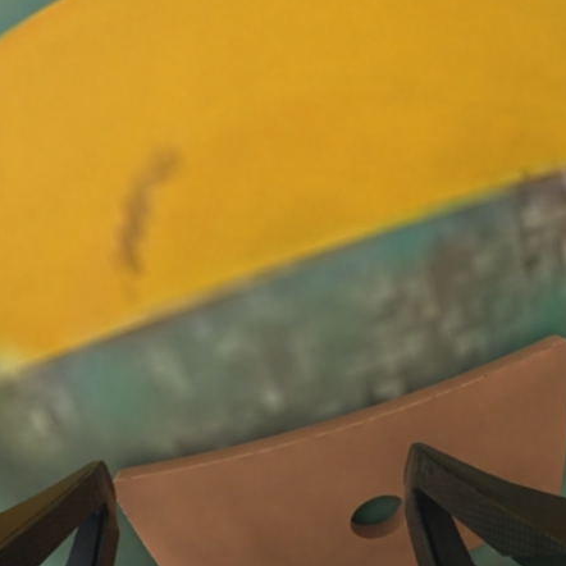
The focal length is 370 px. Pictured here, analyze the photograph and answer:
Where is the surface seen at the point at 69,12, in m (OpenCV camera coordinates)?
(-0.085, -0.115, 0.108)

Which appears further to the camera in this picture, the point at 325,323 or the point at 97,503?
the point at 325,323

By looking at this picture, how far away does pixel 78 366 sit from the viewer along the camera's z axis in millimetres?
125

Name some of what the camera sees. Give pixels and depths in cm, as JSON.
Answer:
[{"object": "panel", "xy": [284, 510], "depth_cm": 12.7}]

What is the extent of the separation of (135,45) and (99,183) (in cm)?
5.6

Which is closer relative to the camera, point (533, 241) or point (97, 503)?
point (97, 503)

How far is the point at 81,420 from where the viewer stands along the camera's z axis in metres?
0.128

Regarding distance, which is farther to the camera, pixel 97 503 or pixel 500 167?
pixel 500 167

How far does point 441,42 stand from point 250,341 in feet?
0.458

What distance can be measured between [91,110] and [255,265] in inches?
3.34

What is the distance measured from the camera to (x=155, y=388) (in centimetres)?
12.8

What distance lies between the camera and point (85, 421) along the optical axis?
0.419 ft

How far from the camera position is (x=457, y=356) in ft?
0.439

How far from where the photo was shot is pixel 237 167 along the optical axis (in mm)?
121

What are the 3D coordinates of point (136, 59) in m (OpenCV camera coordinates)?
(-0.053, -0.084, 0.114)

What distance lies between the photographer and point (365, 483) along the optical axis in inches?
5.01

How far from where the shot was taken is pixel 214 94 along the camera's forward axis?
11.8cm
